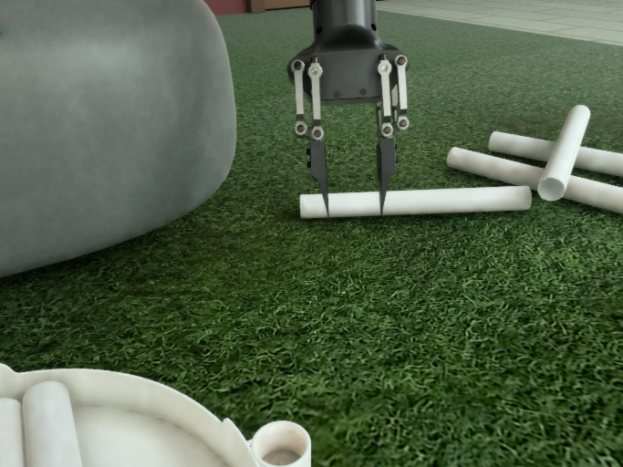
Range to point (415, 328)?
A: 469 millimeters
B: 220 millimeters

A

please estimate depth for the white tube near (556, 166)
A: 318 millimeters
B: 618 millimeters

B

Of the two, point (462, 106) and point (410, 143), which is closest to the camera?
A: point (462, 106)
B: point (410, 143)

B

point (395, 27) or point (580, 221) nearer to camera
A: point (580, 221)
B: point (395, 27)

A

